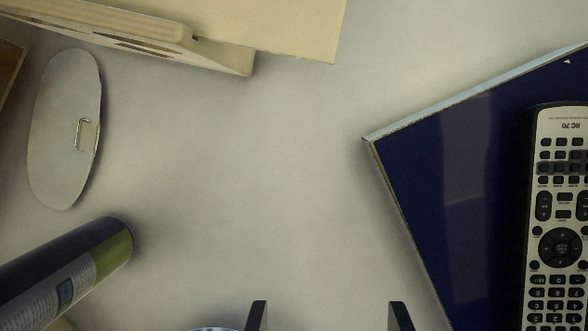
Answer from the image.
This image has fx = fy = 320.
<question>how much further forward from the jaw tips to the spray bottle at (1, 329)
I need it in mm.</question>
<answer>about 22 millimetres</answer>
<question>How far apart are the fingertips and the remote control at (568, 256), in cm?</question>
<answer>about 18.7 centimetres</answer>
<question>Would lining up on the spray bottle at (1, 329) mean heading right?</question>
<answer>no</answer>
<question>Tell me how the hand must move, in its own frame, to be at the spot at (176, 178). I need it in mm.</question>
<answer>134 millimetres to the left, 30 millimetres up, 151 millimetres forward</answer>
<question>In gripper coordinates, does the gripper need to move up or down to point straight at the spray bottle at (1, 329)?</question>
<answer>down</answer>
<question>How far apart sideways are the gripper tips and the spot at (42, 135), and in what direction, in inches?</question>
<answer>9.9 inches to the left</answer>
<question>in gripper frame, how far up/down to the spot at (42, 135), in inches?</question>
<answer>2.7 inches up</answer>
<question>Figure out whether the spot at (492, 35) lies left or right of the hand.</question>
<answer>right</answer>
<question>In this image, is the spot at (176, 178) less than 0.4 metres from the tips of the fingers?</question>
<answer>yes</answer>
